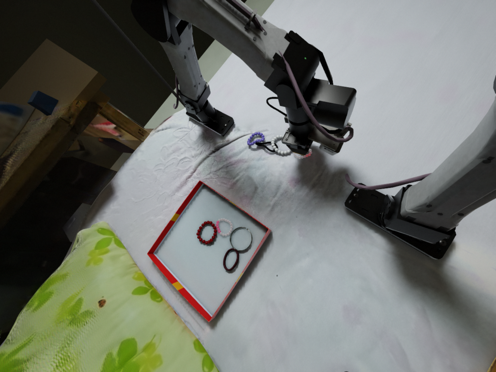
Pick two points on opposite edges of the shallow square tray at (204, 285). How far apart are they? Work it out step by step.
Actual size: about 27.6 cm
Edges: (177, 290), (236, 205)
Size in the image = sqrt((236 - 177)^2 + (290 - 205)^2) = 103 px
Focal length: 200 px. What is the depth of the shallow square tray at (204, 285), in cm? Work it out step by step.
Distance from the camera = focal length * actual size / size in the image = 200 * 27.6 / 103 = 53.6 cm
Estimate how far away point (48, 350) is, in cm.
47.8
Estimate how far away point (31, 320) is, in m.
0.544
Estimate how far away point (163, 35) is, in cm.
33.9
